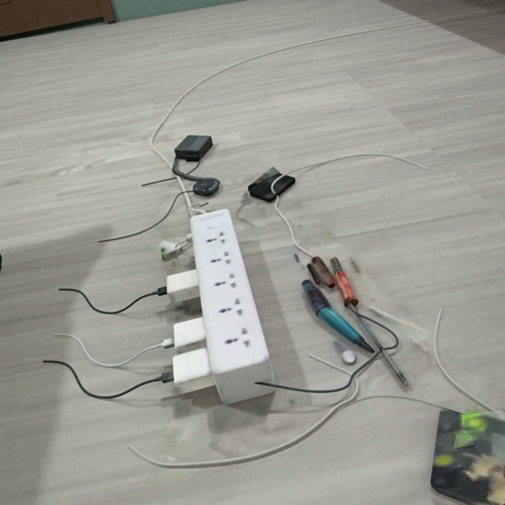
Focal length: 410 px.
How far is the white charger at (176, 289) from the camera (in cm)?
65.3
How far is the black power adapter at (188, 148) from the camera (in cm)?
106.6
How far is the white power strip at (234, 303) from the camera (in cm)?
54.9
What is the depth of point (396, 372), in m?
0.515
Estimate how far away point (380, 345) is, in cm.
54.6
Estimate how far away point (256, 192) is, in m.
0.867
